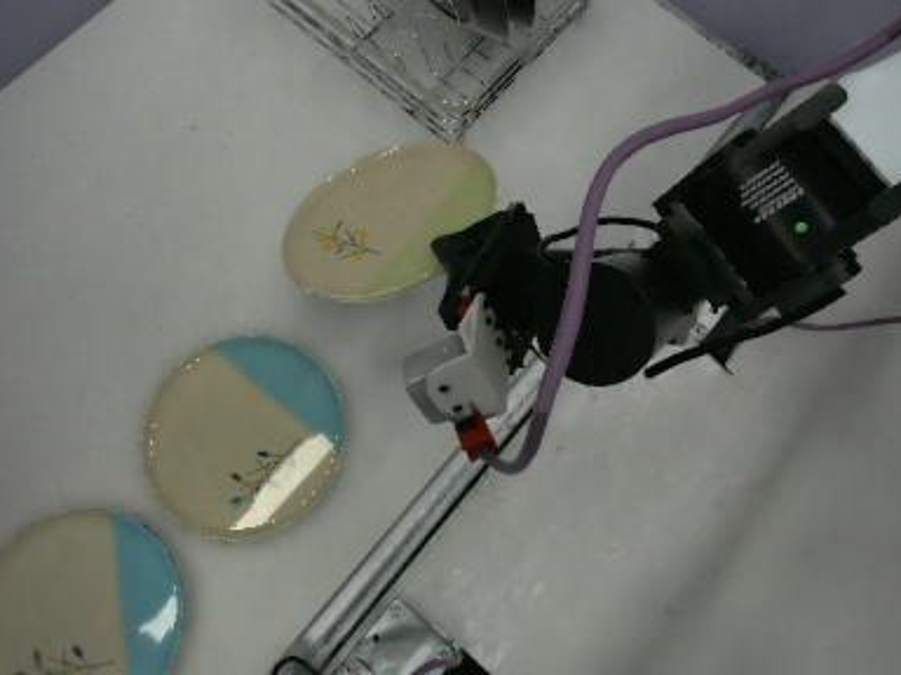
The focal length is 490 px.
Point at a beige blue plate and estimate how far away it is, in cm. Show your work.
Position in the image: (231, 418)
Opposite edges: (141, 438), (344, 438)
Size in pixels = 344 - 141 = 203 px
Real size ≈ 20.9 cm
Distance = focal length × real size / size in pixels = 490 × 20.9 / 203 = 50.4 cm
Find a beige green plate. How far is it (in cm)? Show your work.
Position in the image: (357, 244)
Opposite edges: (286, 274), (494, 170)
Size in pixels = √((494 - 286)² + (274 - 170)²) = 233 px
Real size ≈ 21.3 cm
Distance = focal length × real size / size in pixels = 490 × 21.3 / 233 = 44.8 cm
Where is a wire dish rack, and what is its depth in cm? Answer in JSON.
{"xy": [339, 26], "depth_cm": 50.7}
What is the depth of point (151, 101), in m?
0.603
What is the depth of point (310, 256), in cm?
45.4
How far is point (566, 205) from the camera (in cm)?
59.3
